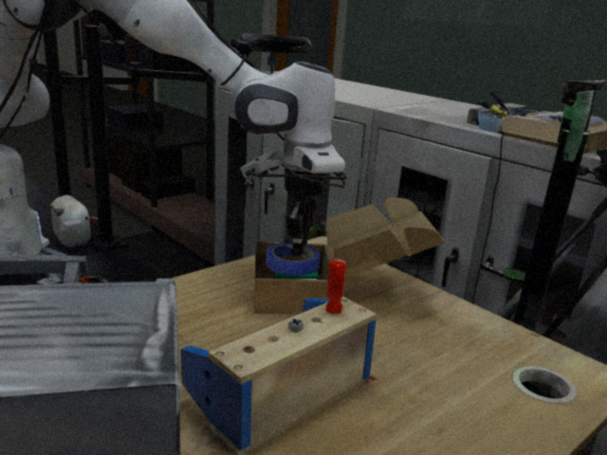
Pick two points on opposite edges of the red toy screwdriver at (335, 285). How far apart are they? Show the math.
Actual span: about 8.2 cm
Opposite edges: (333, 313), (338, 258)
Span in pixels = sqrt((338 - 333)^2 + (313 - 258)^2) = 55 px
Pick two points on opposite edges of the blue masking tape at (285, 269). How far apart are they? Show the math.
Actual span: about 9.9 cm
Opposite edges: (266, 258), (319, 258)
Span in pixels = 319 - 266 = 53 px
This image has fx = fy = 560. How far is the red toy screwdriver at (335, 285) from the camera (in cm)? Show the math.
Depth = focal length * actual span / span in pixels = 560 * 8.2 / 55 = 83.5 cm
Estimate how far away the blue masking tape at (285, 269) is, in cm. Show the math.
Depth = focal length * actual span / span in pixels = 560 * 9.9 / 53 = 104.6 cm
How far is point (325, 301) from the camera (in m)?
0.881
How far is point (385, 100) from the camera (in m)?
2.065
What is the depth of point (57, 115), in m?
1.567
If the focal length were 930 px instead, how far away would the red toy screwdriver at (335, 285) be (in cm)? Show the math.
Depth = focal length * actual span / span in pixels = 930 * 8.2 / 55 = 138.7 cm
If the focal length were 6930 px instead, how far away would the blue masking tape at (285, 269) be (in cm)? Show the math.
Depth = focal length * actual span / span in pixels = 6930 * 9.9 / 53 = 1294.5 cm
